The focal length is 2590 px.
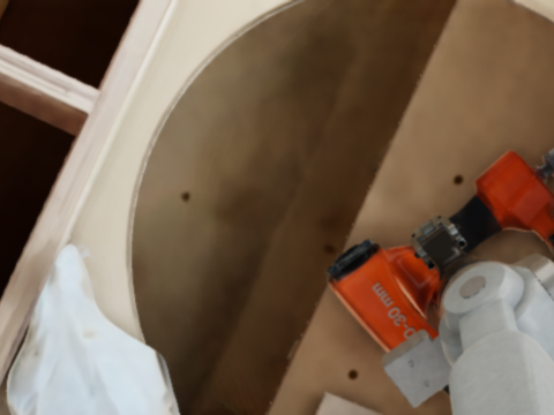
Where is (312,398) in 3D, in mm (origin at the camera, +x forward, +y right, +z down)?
(2219, 30, 164)

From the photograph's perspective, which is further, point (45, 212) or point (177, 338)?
point (177, 338)

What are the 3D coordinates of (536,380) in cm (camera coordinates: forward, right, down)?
(175.8, 17.6, 11.8)

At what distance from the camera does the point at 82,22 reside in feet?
8.619

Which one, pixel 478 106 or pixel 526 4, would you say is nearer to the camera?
pixel 526 4

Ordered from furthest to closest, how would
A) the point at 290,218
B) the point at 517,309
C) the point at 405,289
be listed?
the point at 290,218 > the point at 405,289 > the point at 517,309

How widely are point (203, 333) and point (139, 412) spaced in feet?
1.382

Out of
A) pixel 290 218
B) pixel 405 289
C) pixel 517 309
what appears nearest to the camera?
pixel 517 309

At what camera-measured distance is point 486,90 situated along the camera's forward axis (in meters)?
2.239

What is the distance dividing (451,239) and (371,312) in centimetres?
12.6

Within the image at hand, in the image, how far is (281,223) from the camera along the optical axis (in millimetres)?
2322

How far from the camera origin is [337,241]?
2377 millimetres

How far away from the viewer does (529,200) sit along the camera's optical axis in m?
2.184

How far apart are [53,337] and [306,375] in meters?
0.410

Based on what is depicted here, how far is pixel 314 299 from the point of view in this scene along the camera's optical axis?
2.376 metres

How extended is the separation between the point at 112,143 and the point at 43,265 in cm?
11.8

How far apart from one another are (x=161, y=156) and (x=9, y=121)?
45.1 cm

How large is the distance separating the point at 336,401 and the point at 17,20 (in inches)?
25.10

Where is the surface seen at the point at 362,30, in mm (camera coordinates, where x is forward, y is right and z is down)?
(2329, 77, -159)

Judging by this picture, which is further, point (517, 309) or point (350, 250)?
point (350, 250)

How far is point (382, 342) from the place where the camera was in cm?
217.1

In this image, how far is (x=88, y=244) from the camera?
1.929 metres

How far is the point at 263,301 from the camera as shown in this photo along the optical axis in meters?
2.332
